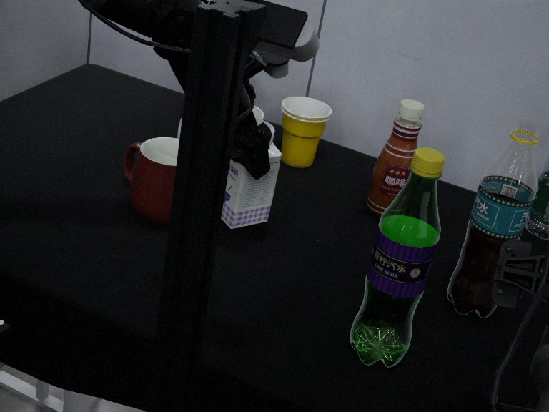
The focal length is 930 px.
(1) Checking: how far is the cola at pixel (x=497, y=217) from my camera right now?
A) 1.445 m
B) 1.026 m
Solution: B
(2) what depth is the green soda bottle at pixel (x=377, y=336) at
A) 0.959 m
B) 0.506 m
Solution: A
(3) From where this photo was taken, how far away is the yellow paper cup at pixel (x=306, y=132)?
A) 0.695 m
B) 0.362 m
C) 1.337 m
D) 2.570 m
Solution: C
